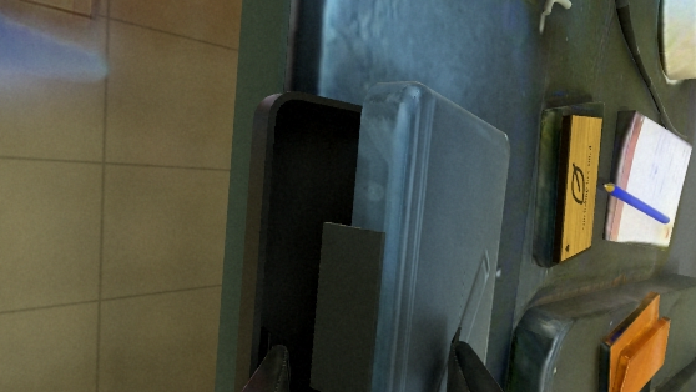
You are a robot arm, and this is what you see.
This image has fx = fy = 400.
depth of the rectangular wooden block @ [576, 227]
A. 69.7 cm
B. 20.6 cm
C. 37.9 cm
B

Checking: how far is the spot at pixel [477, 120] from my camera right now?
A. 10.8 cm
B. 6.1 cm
A

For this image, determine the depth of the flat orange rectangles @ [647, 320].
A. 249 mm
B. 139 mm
A

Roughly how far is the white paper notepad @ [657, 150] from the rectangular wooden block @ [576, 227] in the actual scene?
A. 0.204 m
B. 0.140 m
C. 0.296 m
B

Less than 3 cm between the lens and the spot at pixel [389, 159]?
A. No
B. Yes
A

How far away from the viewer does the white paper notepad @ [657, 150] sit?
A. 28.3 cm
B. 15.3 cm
A

